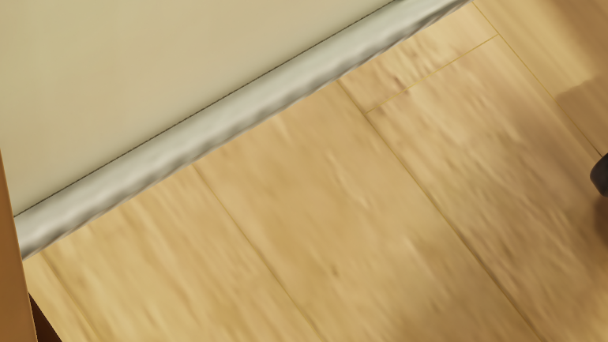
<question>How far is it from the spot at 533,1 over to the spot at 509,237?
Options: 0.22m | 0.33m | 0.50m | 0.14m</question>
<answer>0.22m</answer>
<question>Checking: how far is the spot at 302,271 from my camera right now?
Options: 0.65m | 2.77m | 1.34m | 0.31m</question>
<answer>1.34m</answer>
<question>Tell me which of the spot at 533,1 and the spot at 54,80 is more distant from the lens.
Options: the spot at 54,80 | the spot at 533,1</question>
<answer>the spot at 533,1</answer>
